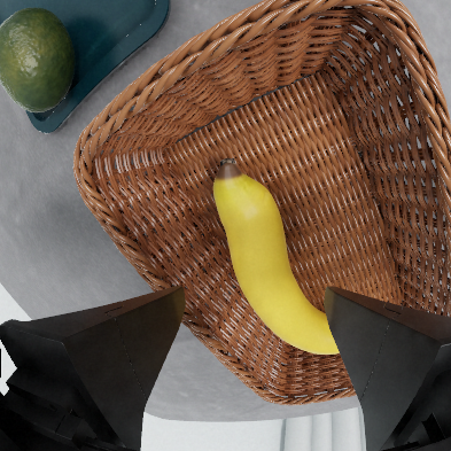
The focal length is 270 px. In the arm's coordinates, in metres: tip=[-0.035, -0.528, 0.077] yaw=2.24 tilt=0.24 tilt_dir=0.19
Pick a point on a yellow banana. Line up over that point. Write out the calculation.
Yellow banana: pixel (238, 215)
Spot straight below the gripper: (265, 236)
Gap right in the picture: about -0.015 m
Gap up in the picture: about 0.015 m
Picture right, in the arm's axes = (cos(yaw), sin(yaw)) = (cos(2.24), sin(2.24)) = (-0.620, 0.784)
Picture up, in the arm's axes = (-sin(yaw), cos(yaw)) = (-0.784, -0.620)
Move = gap right * picture right + gap up * picture up = -0.015 * (-0.620, 0.784) + 0.015 * (-0.784, -0.620) = (-0.002, -0.021) m
Target = tip + move = (-0.035, -0.528) + (-0.002, -0.021) = (-0.037, -0.549) m
Distance to move = sqrt((-0.002)^2 + (-0.021)^2) = 0.021 m
Lined up before the move (within 0.02 m)? 0.021 >= 0.02, so no
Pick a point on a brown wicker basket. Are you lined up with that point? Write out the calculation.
Brown wicker basket: pixel (340, 193)
Spot straight below the gripper: (265, 236)
Gap right in the picture: about 0.048 m
Gap up in the picture: about 0.016 m
Picture right, in the arm's axes = (cos(yaw), sin(yaw)) = (cos(2.24), sin(2.24)) = (-0.620, 0.784)
Picture up, in the arm's axes = (-sin(yaw), cos(yaw)) = (-0.784, -0.620)
Move = gap right * picture right + gap up * picture up = 0.048 * (-0.620, 0.784) + 0.016 * (-0.784, -0.620) = (-0.042, 0.028) m
Target = tip + move = (-0.035, -0.528) + (-0.042, 0.028) = (-0.077, -0.500) m
Distance to move = sqrt((-0.042)^2 + 0.028^2) = 0.050 m
Lined up (within 0.02 m)? 0.050 >= 0.02, so no
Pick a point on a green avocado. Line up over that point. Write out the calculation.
Green avocado: pixel (31, 45)
Spot straight below the gripper: (265, 236)
Gap right in the picture: about -0.143 m
Gap up in the picture: about 0.135 m
Picture right, in the arm's axes = (cos(yaw), sin(yaw)) = (cos(2.24), sin(2.24)) = (-0.620, 0.784)
Picture up, in the arm's axes = (-sin(yaw), cos(yaw)) = (-0.784, -0.620)
Move = gap right * picture right + gap up * picture up = -0.143 * (-0.620, 0.784) + 0.135 * (-0.784, -0.620) = (-0.017, -0.196) m
Target = tip + move = (-0.035, -0.528) + (-0.017, -0.196) = (-0.052, -0.724) m
Distance to move = sqrt((-0.017)^2 + (-0.196)^2) = 0.197 m
Lined up before the move (within 0.02 m)? 0.197 >= 0.02, so no
